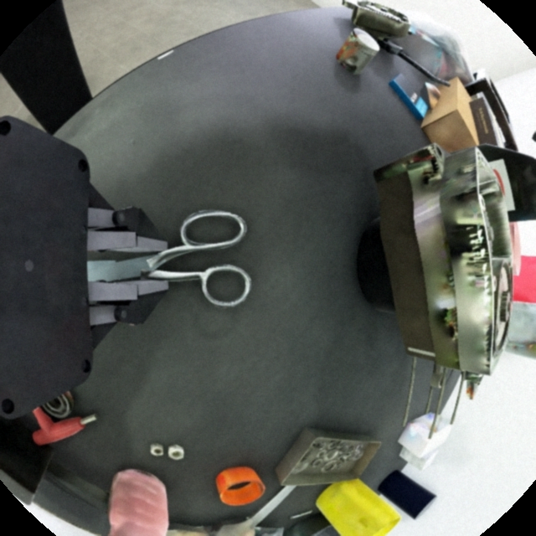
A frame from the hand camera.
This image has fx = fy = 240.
1. image from the wrist: is it up or down to get on the orange ring at [227, 477]
(A) down
(B) up
A
2. Across and up/down, how far is the grey engine crankcase at [416, 251] from where the TCP is pointing?
(A) left by 202 millimetres and up by 12 millimetres
(B) right by 202 millimetres and up by 12 millimetres
B
3. I'm aiming for the orange ring at [227, 477]: left or right from here?
(A) right
(B) left
A
4. i need the depth for the grey engine crankcase at [416, 251]
(A) 164 millimetres
(B) 104 millimetres
A
5. Question for the scene: gripper goes 40 millimetres ahead in its facing direction — is the orange ring at [227, 477] still beyond it?
(A) No
(B) Yes
A
